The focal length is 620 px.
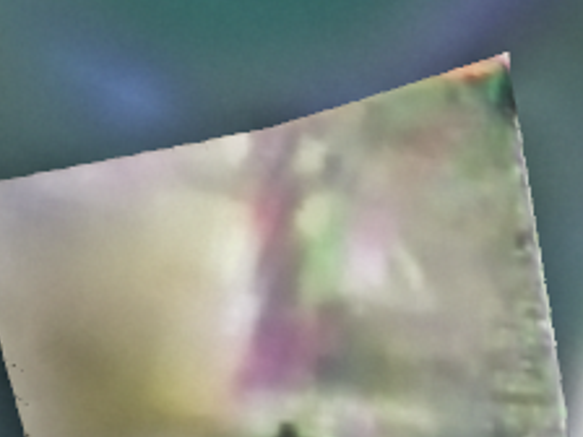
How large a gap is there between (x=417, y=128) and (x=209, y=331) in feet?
0.197

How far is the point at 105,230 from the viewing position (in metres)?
0.113

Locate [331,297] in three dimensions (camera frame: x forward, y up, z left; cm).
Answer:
(11.5, -1.5, -0.7)

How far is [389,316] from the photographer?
11.5 centimetres

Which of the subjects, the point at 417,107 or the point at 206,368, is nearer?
the point at 206,368

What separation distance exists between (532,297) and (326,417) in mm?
48

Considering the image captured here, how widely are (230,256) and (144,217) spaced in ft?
0.056

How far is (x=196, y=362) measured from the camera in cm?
10.7

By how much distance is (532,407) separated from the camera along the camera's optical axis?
11.2 centimetres

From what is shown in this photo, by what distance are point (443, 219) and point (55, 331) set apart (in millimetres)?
74

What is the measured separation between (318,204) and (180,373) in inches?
1.60

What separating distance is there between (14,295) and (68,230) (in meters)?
0.014

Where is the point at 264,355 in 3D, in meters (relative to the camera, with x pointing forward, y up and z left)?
(0.109, -0.024, 0.005)

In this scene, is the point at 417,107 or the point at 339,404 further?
the point at 417,107

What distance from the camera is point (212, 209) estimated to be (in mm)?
118

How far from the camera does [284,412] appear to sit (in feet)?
0.348

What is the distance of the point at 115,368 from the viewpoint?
105mm

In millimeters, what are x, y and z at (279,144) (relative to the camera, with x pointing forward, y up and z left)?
(124, 14, 2)

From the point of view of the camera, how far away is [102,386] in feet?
0.340

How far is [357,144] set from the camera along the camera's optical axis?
127mm
